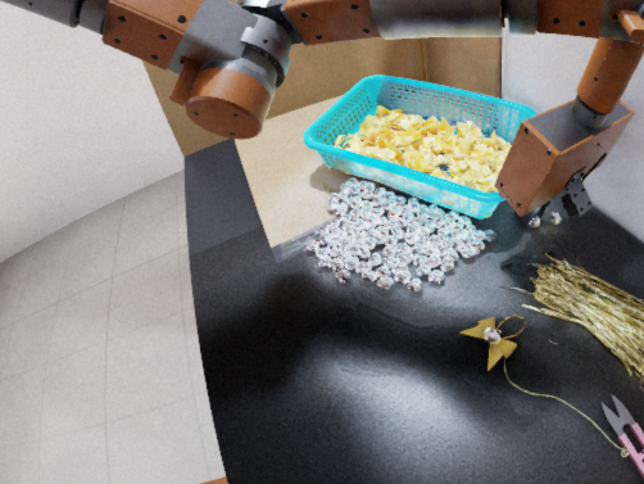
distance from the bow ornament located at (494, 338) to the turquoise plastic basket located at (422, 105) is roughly 395 millimetres
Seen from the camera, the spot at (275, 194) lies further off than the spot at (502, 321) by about 215 millimetres.
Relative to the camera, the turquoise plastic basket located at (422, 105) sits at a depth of 544 millimetres.
